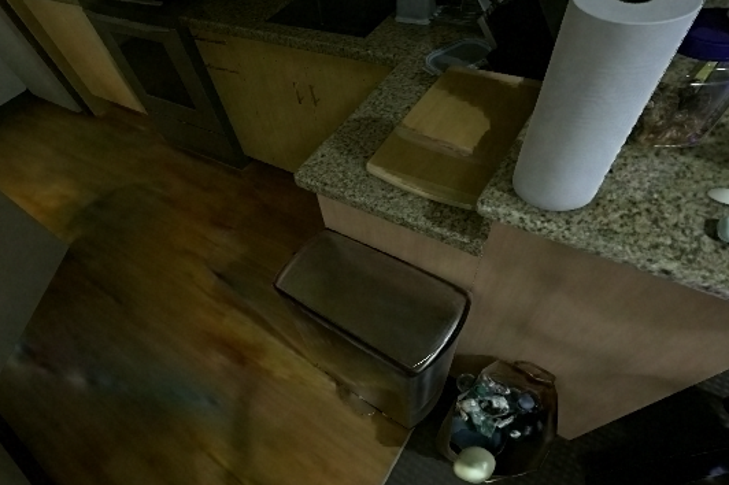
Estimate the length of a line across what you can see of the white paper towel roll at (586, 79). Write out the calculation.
True size ≈ 13.4 cm
Edges: (550, 59), (642, 111)
Size in pixels = sqrt((642 - 550)^2 + (111 - 59)^2) = 106 px
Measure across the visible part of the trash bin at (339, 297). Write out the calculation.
True size ≈ 51.0 cm
Edges: (274, 290), (450, 366)
Size in pixels = sqrt((450 - 274)^2 + (366 - 290)^2) = 192 px
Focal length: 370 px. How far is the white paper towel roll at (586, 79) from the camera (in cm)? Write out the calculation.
Depth = focal length * true size / size in pixels = 370 * 13.4 / 106 = 46.8 cm
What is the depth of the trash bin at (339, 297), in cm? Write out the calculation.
Depth = focal length * true size / size in pixels = 370 * 51.0 / 192 = 98.3 cm
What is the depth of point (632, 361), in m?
0.772
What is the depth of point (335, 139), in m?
0.982
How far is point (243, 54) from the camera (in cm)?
158.8
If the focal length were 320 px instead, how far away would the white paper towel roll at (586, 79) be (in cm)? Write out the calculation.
Depth = focal length * true size / size in pixels = 320 * 13.4 / 106 = 40.5 cm
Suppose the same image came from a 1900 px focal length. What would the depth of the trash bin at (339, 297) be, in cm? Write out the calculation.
Depth = focal length * true size / size in pixels = 1900 * 51.0 / 192 = 504.7 cm
